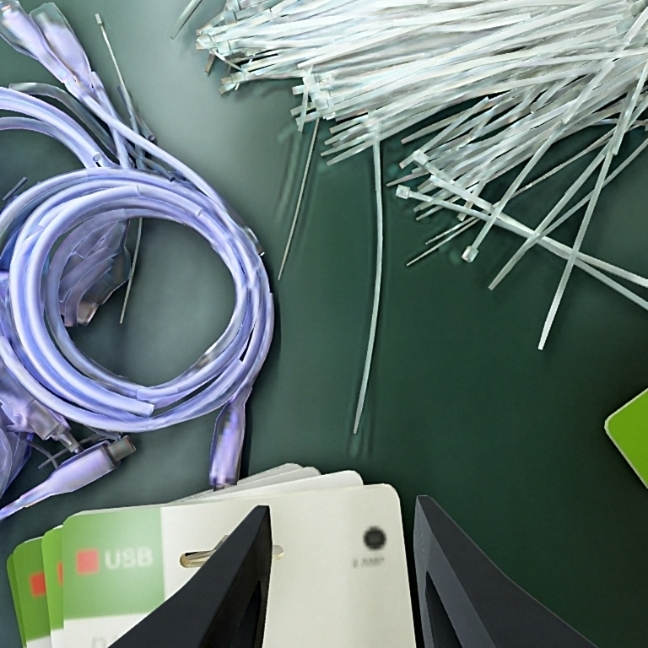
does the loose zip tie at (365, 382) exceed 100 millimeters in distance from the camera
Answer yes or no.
yes
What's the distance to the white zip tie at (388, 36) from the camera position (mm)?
The camera sees the white zip tie at (388, 36) at a depth of 165 millimeters.
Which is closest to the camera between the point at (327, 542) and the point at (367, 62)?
Between the point at (367, 62) and the point at (327, 542), the nearer to the camera turns out to be the point at (327, 542).
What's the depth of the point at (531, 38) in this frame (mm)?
The camera sees the point at (531, 38) at a depth of 165 millimeters.
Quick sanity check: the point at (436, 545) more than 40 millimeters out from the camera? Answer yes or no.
yes
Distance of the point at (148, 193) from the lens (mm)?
The estimated depth of the point at (148, 193) from the camera is 153 millimeters.
